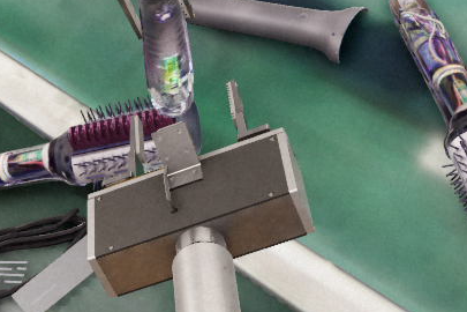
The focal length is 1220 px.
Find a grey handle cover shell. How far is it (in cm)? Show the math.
Pixel: (166, 10)
Opposite edges: (143, 51), (189, 40)
Size in pixels = sqrt((189 - 143)^2 + (51 - 40)^2) = 47 px
Actual size ≈ 4.3 cm
Distance from the camera = focal length * actual size / size in pixels = 1220 * 4.3 / 47 = 111.6 cm
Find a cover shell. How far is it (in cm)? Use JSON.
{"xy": [228, 15], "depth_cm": 135.4}
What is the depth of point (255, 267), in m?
1.14
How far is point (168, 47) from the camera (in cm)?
112.3
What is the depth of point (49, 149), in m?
1.27
